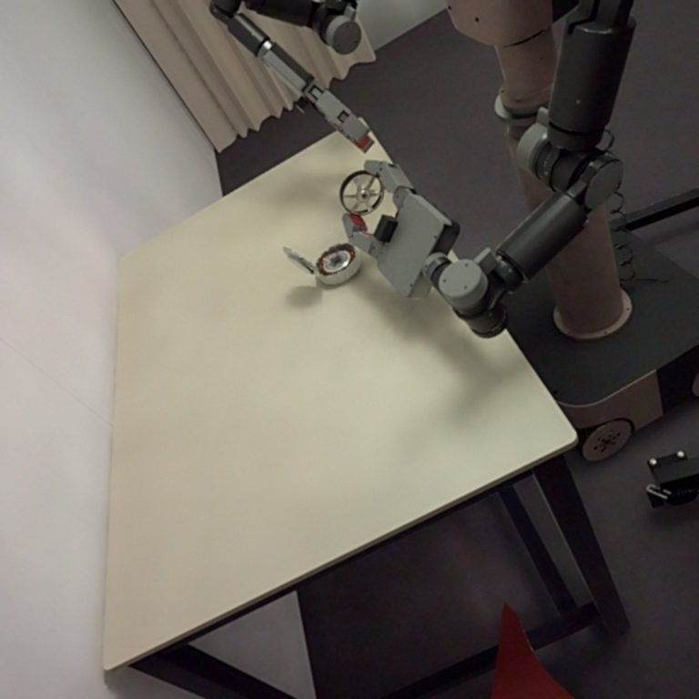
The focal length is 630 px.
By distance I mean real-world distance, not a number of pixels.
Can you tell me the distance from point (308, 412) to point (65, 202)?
1.006 m

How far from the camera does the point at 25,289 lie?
4.242 ft

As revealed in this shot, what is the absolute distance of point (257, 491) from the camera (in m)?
1.041

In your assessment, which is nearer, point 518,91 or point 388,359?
point 388,359

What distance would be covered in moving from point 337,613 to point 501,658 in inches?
25.63

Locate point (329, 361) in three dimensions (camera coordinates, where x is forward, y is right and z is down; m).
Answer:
(1.160, -0.037, 0.022)

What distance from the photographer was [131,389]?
1377 millimetres

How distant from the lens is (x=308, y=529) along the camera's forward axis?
0.950m

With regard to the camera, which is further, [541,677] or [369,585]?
[369,585]

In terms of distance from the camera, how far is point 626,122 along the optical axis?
246.5cm

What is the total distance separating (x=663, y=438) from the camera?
1.626 m

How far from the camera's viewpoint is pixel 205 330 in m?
1.394

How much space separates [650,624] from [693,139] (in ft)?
5.565

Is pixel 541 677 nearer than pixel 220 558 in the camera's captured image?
No

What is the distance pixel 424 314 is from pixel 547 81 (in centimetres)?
48.7

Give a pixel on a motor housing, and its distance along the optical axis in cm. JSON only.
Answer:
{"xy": [327, 266], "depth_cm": 130.4}

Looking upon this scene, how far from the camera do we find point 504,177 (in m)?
2.582

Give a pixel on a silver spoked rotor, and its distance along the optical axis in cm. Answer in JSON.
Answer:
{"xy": [365, 192], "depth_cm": 118.3}

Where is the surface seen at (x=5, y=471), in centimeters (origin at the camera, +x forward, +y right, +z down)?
(99.1, -53.8, 19.1)
